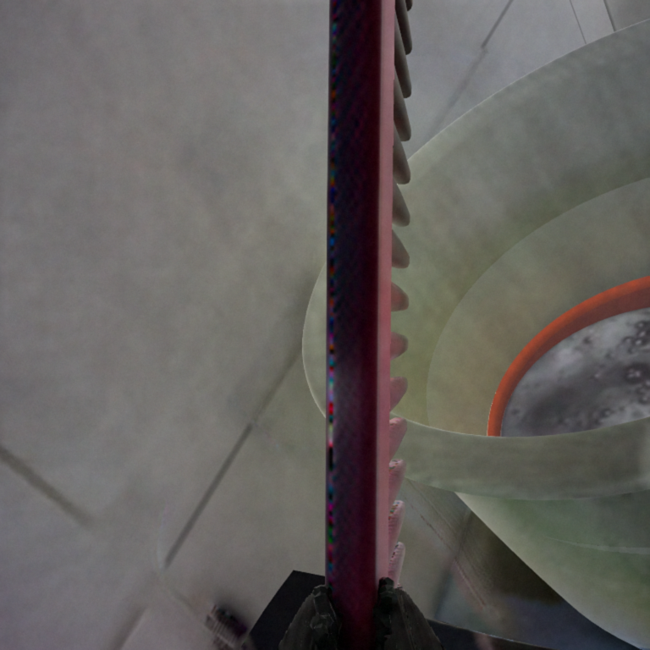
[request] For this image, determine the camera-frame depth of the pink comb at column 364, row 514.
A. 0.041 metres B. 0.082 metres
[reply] B
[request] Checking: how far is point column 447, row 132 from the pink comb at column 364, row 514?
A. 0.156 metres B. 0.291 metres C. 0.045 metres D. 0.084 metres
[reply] B
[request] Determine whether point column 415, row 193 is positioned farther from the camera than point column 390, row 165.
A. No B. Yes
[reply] B
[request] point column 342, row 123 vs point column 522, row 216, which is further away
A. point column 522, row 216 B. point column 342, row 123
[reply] A
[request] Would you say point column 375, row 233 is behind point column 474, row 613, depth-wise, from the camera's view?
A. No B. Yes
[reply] A
